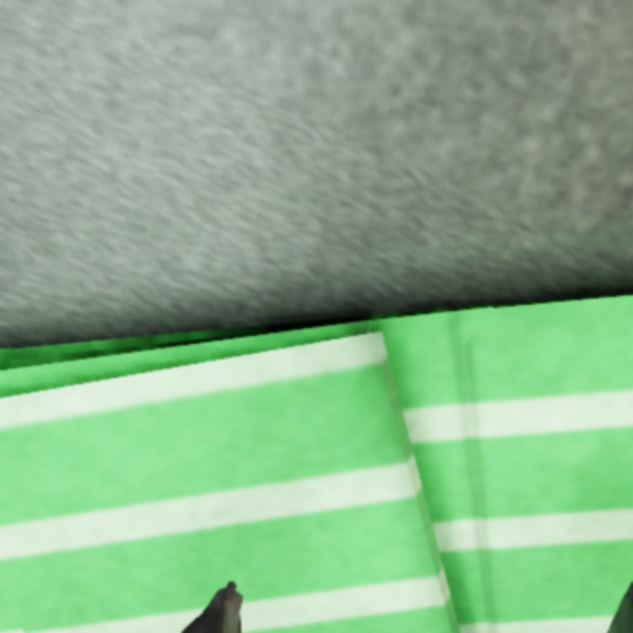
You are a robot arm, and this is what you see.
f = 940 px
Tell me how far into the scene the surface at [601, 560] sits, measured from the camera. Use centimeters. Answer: 17.2 cm
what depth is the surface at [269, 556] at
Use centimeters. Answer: 16.5 cm
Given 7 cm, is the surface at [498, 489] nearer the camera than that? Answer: no
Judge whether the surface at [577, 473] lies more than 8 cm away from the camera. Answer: yes
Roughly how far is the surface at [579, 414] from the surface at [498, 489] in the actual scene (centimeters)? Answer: 2.1 cm
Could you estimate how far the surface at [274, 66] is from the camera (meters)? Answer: 0.137 m
